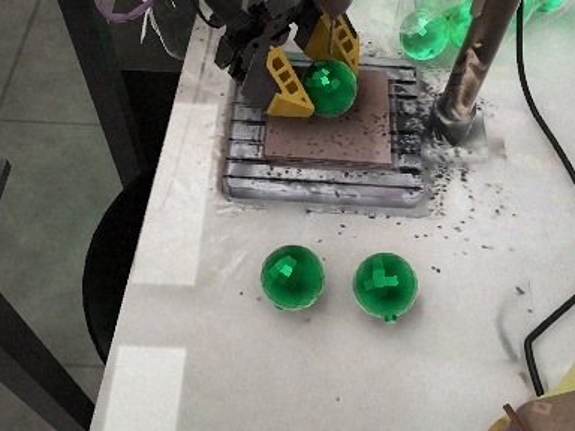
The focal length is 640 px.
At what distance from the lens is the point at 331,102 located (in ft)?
1.796

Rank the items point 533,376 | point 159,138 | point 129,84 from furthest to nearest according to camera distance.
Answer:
point 159,138
point 129,84
point 533,376

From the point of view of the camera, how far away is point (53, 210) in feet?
4.700

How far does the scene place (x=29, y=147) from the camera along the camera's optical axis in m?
1.524

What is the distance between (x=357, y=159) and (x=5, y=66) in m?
1.395

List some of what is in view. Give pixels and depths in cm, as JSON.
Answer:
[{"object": "green ball", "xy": [283, 270], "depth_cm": 47.7}]

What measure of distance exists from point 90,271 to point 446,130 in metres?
0.586

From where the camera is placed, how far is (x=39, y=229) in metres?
1.405

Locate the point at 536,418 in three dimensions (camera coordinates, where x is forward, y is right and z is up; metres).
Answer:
(0.422, 0.167, -0.136)

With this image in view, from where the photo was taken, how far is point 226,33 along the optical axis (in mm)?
544

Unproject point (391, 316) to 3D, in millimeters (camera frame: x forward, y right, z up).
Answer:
(484, 79, -77)

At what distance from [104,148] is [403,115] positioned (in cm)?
107.1

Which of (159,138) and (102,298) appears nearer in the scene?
(102,298)

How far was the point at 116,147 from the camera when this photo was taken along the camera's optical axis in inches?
43.62

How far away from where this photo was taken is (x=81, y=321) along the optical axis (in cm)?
129.4

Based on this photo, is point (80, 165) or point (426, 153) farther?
point (80, 165)

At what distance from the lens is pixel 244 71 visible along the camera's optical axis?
0.560 m

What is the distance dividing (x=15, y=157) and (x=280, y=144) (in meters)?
1.134
